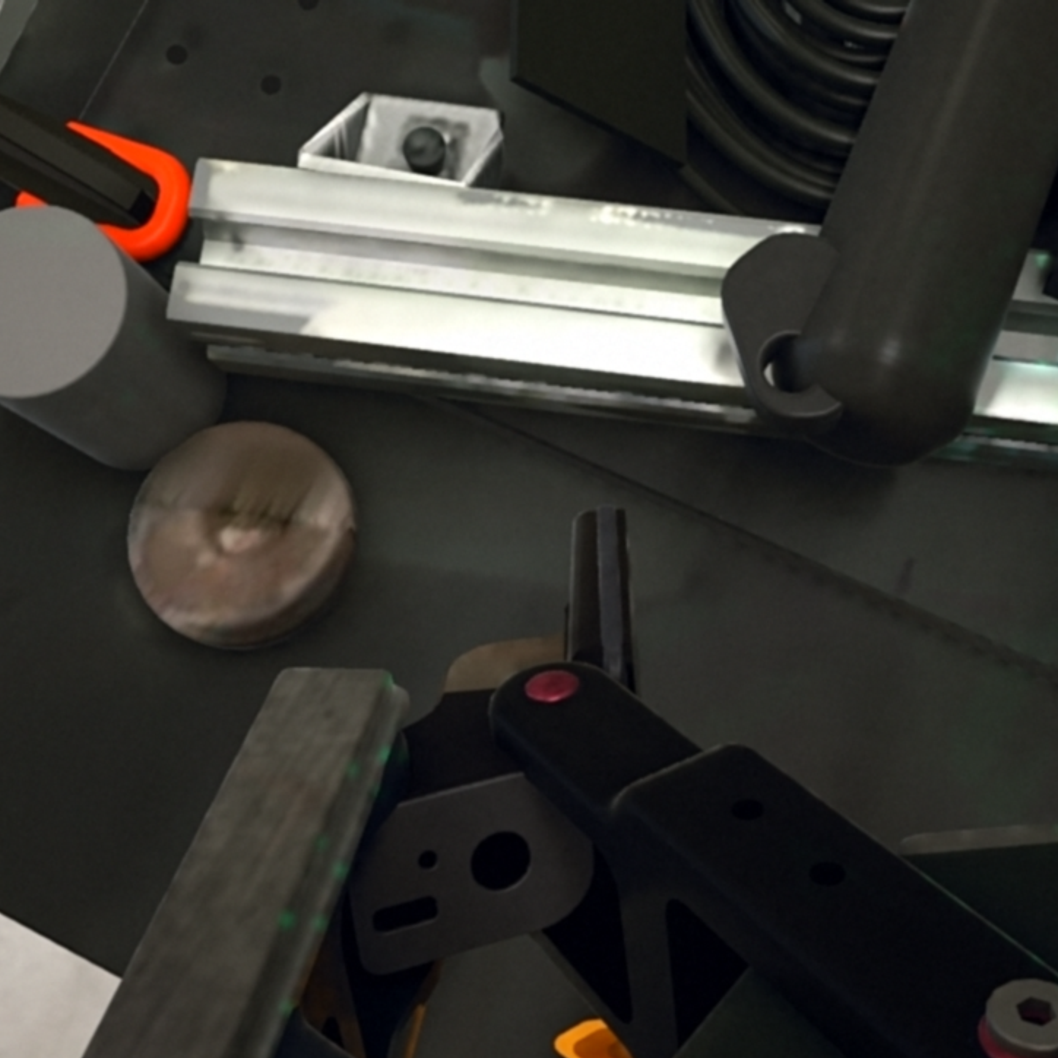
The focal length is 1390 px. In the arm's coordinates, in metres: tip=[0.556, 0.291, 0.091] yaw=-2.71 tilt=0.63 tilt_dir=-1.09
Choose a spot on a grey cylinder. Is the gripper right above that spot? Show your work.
Grey cylinder: pixel (0, 306)
Where the gripper would land: (814, 657)
Error right in the image ≈ -0.171 m
Error up in the image ≈ 0.085 m
Image right, in the arm's axes = (cos(yaw), sin(yaw)) = (cos(-2.71), sin(-2.71)) = (-0.908, -0.418)
Image up, in the arm's axes = (-sin(yaw), cos(yaw)) = (0.418, -0.908)
Move = error right · image right + error up · image up = -0.171 · (-0.908, -0.418) + 0.085 · (0.418, -0.908) = (0.191, -0.006) m
Target = tip + move = (0.556, 0.291) + (0.191, -0.006) = (0.747, 0.285) m
Length of the move = √(0.191² + (-0.006)²) = 0.191 m
Lined up (within 0.02 m)? 0.191 ≥ 0.02, so no
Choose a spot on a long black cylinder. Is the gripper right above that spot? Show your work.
Long black cylinder: pixel (862, 291)
Where the gripper would land: (814, 657)
Error right in the image ≈ 0.009 m
Error up in the image ≈ 0.058 m
Image right, in the arm's axes = (cos(yaw), sin(yaw)) = (cos(-2.71), sin(-2.71)) = (-0.908, -0.418)
Image up, in the arm's axes = (-sin(yaw), cos(yaw)) = (0.418, -0.908)
Move = error right · image right + error up · image up = 0.009 · (-0.908, -0.418) + 0.058 · (0.418, -0.908) = (0.016, -0.056) m
Target = tip + move = (0.556, 0.291) + (0.016, -0.056) = (0.572, 0.235) m
Length of the move = √(0.016² + (-0.056)²) = 0.058 m
Lined up (within 0.02 m)? 0.058 ≥ 0.02, so no
